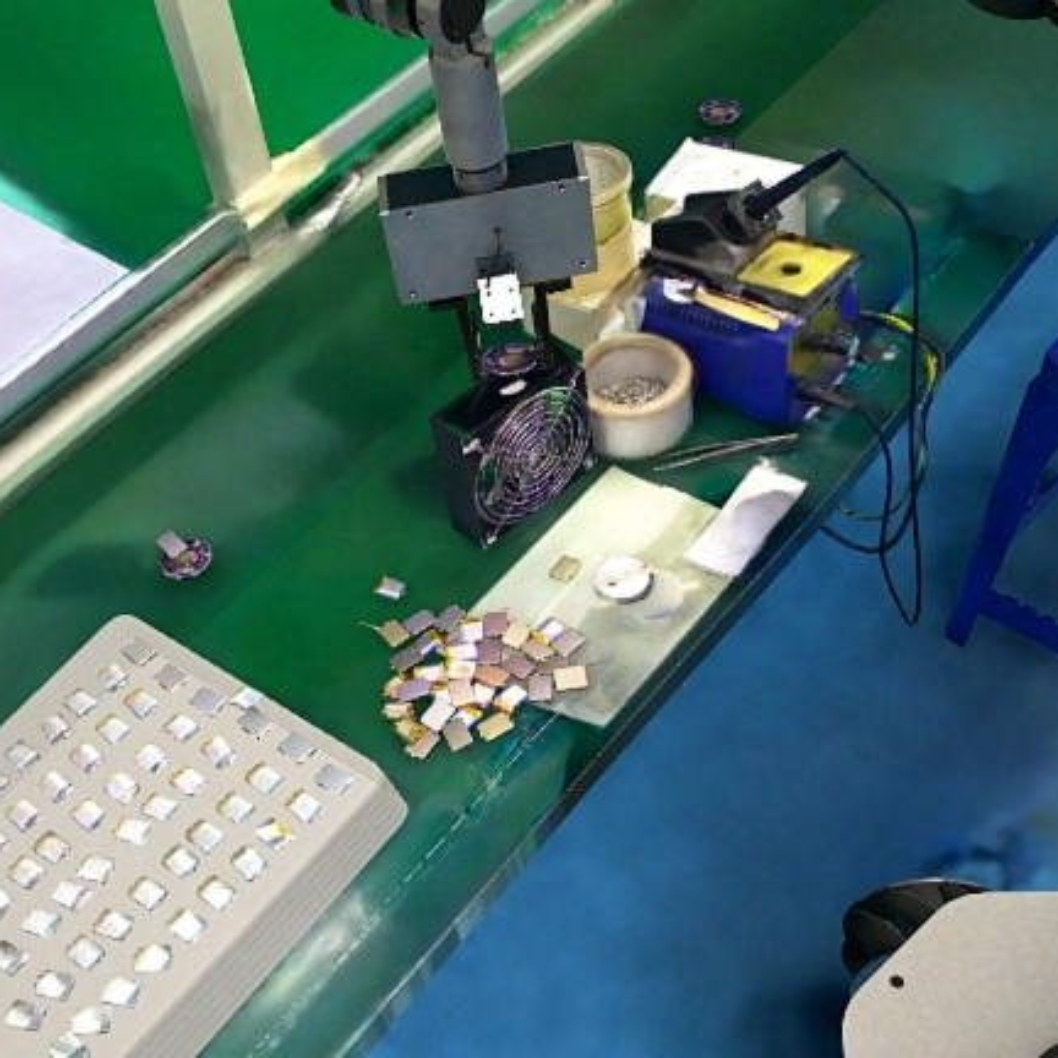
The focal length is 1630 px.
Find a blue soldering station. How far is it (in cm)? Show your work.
Pixel: (743, 353)
Endpoints: (676, 344), (856, 351)
Size in the image = √((856 - 676)² + (351 - 344)²) = 180 px
Actual size ≈ 14.8 cm
Depth = focal length · actual size / size in the image = 1630 · 14.8 / 180 = 134.0 cm
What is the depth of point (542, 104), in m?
1.777
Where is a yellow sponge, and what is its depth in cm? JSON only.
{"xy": [792, 270], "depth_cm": 135.1}
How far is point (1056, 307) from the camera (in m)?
2.504
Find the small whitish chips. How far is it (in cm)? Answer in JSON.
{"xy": [118, 995], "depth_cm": 103.5}
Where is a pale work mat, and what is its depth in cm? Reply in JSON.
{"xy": [630, 513], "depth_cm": 133.0}
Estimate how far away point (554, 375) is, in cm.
127.8
